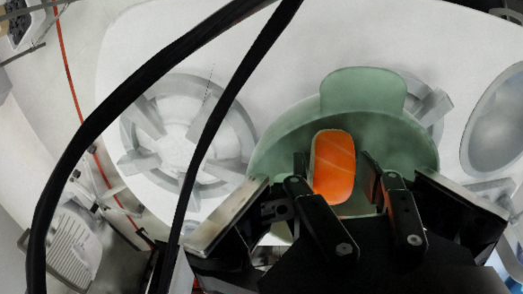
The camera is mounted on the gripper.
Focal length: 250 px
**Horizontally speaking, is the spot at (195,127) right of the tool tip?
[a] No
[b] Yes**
a

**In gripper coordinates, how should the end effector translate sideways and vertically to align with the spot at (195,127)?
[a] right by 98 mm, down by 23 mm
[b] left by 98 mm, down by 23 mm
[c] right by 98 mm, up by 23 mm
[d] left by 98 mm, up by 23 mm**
d

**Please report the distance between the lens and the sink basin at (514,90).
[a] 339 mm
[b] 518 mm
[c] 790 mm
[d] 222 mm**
d

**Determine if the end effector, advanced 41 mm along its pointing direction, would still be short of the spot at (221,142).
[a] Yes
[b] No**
b

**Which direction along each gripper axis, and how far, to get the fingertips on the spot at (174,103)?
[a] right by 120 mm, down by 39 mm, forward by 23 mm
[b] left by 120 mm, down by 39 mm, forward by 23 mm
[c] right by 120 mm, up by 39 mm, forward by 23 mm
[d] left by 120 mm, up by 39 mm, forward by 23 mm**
d

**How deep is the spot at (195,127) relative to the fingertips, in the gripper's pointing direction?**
8 mm.

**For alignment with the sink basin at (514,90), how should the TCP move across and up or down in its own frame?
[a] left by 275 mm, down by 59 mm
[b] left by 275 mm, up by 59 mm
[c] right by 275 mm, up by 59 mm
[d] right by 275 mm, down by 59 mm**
c

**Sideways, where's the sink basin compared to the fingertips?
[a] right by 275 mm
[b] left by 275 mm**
a

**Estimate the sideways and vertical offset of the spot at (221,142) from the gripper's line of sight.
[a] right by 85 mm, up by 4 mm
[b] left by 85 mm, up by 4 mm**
b

